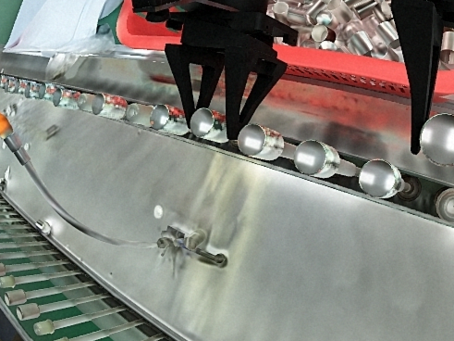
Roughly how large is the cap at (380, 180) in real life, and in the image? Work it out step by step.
True size: about 2.5 cm
Opposite edges: (380, 159), (380, 198)
Apparent size = 198 - 159 = 39 px
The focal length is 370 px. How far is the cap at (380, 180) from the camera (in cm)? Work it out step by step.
Distance from the camera = focal length * true size / apparent size = 370 * 2.5 / 39 = 23.7 cm
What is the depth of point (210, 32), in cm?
27.4
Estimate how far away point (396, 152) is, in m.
0.411
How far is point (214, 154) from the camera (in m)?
0.551
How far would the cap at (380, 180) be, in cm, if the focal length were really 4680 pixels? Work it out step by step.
Distance from the camera = focal length * true size / apparent size = 4680 * 2.5 / 39 = 300.0 cm
